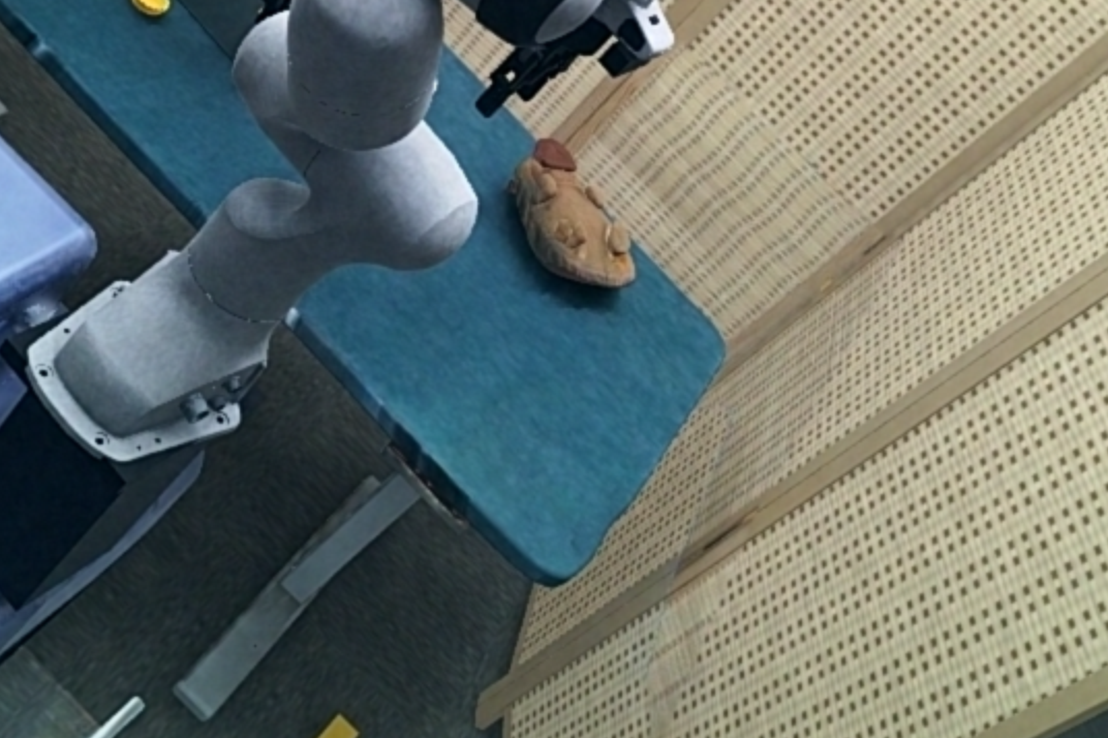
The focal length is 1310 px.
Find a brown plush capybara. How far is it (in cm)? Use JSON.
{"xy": [563, 216], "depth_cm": 178.7}
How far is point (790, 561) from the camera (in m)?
1.79
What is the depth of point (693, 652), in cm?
186.9
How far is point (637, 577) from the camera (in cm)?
208.8
